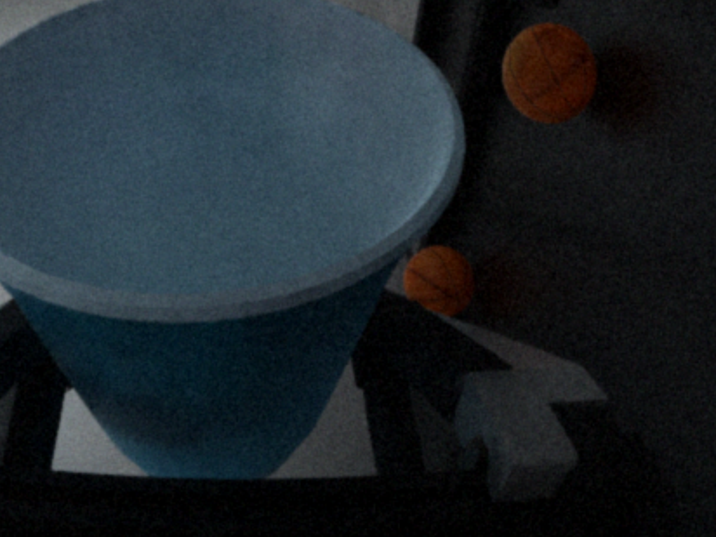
[request] What depth would a depth sensor at the camera report for the spot at pixel [522, 87], in cm?
[reply] Roughly 35.8 centimeters
[request] Along the viewing direction, how far away is the spot at pixel [317, 63], in cm?
[reply] Roughly 13.1 centimeters
[request] What's the depth of the blue cup at [136, 216] in this frame, in cm?
[reply] Roughly 15.2 centimeters
[request] Find the real distance, not the image one, between the blue cup at [136, 216] and the spot at pixel [522, 87]. Answer in cm.
[reply] Roughly 27.8 centimeters
[request] Need depth of the spot at pixel [209, 134] from the camera. Answer in cm.
[reply] Roughly 14.7 centimeters
